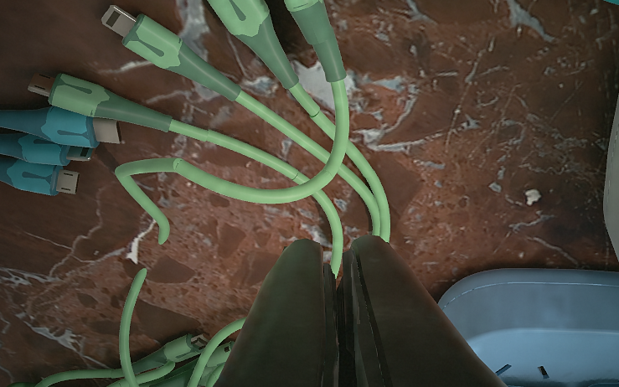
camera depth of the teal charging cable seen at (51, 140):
218 mm
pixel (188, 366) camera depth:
297 mm
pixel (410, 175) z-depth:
233 mm
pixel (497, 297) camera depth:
246 mm
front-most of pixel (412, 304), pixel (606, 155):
Pixel (412, 304)
